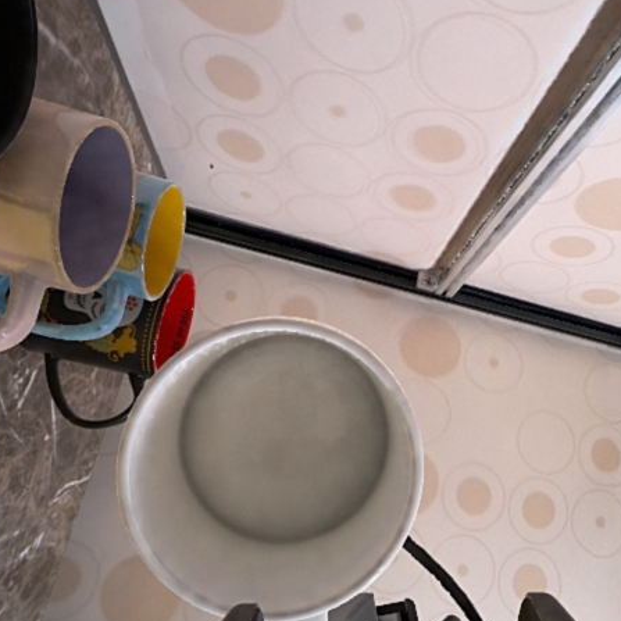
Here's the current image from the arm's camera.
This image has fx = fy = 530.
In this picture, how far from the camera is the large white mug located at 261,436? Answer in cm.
Roughly 22 centimeters
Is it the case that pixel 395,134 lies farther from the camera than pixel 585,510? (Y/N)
N
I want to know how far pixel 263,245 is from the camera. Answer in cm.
Roughly 87 centimeters
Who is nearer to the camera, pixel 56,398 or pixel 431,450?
Pixel 56,398
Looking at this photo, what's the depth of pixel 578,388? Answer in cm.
Roughly 86 centimeters
